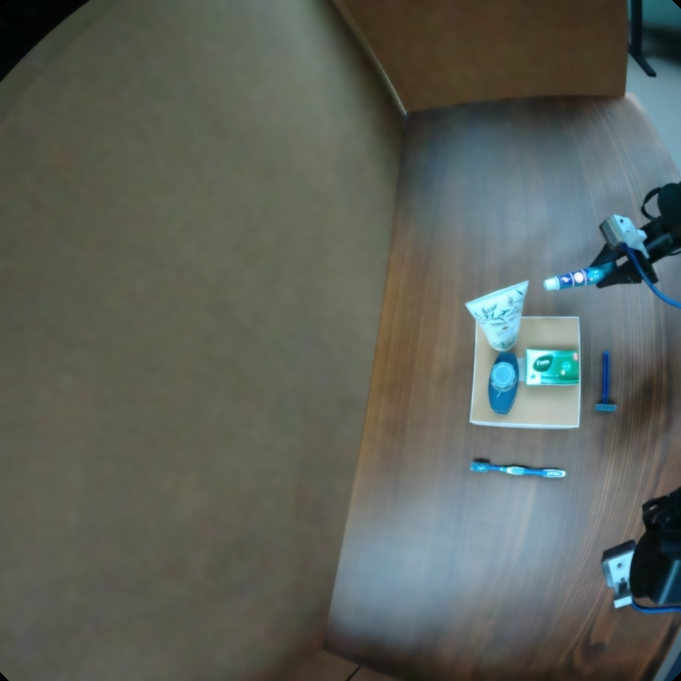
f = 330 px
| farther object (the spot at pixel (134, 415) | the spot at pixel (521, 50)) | The spot at pixel (521, 50) |
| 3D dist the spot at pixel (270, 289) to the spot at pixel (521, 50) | 924mm |
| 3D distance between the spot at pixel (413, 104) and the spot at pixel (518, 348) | 849mm |
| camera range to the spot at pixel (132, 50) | 199mm |
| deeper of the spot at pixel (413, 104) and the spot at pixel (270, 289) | The spot at pixel (413, 104) |
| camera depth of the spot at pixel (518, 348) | 485mm |
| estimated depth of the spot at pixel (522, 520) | 483mm |
